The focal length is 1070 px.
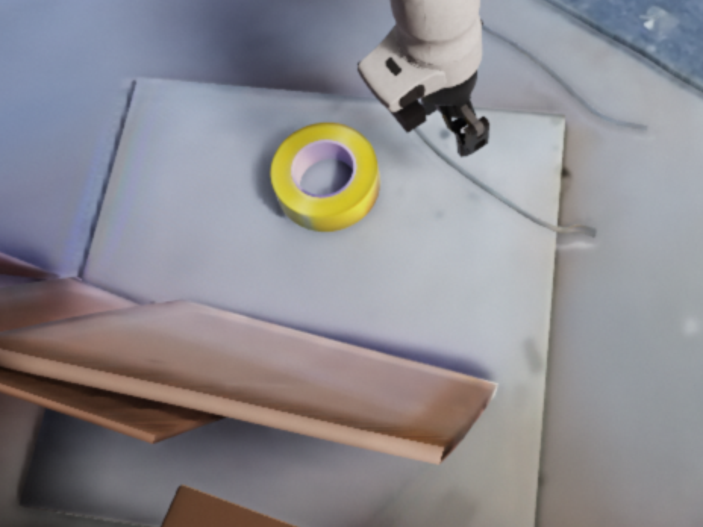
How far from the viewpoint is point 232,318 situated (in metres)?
1.286

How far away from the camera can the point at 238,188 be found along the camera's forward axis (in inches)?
55.20

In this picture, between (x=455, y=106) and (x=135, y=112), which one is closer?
(x=455, y=106)

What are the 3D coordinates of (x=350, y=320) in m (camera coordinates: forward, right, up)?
(1.313, 0.000, -0.068)

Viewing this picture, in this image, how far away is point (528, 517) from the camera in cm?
119.8

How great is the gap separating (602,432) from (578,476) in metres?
0.059

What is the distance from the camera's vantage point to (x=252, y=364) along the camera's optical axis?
104.4cm

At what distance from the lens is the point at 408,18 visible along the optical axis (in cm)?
100.1

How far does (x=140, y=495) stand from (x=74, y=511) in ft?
0.246

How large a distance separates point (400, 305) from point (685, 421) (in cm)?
36.4

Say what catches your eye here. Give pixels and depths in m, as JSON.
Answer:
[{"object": "yellow tape roll", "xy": [285, 161], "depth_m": 1.359}, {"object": "brown cardboard", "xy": [318, 396], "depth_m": 0.965}]

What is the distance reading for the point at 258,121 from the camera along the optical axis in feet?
4.719

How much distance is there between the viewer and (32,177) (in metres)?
1.465

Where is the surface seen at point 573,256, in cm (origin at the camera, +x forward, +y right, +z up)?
(133.0, 28.0, 0.9)

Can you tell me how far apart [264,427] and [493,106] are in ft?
1.712

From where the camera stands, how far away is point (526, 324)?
1.284 metres
